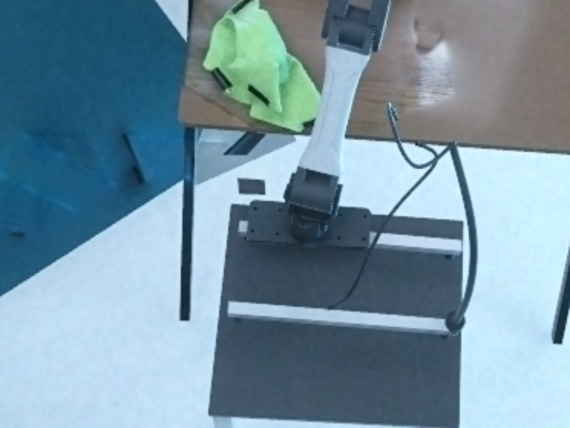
Check whether the width of the green cloth is under 0.081 m. True or false? -> False
please estimate depth for the green cloth
Roughly is fine. -> 2.1 m
